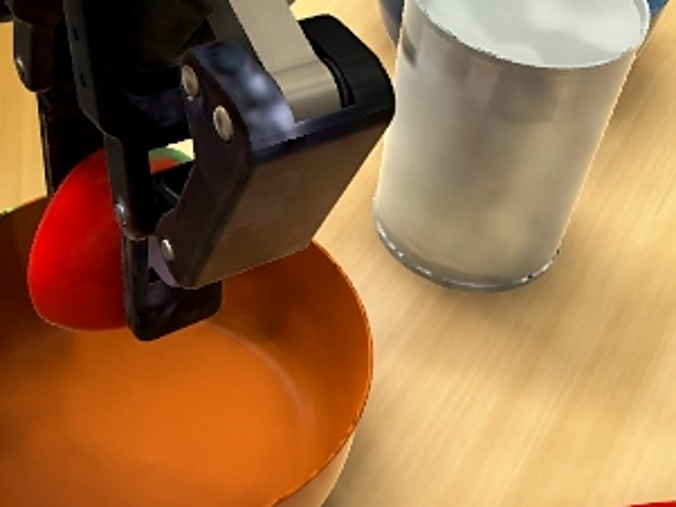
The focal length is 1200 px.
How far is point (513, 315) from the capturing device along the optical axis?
39.5cm

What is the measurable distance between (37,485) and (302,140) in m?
0.180

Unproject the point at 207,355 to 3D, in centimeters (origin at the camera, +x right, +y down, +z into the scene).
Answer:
(-3.9, 3.1, 36.3)

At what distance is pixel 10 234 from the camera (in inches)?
13.49

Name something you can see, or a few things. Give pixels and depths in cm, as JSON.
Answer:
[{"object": "white can", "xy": [486, 173], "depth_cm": 36.2}]

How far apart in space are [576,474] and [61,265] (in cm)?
16.9

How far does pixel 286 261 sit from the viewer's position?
355 mm

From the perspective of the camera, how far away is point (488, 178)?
1.190 feet

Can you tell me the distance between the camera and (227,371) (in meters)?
0.360

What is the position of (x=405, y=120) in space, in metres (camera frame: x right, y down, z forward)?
(0.021, -0.041, 0.371)

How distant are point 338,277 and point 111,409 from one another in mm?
75

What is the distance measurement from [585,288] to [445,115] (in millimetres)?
92

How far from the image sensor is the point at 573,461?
356 millimetres

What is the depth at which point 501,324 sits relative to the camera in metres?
0.391

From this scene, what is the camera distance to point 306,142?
184 mm
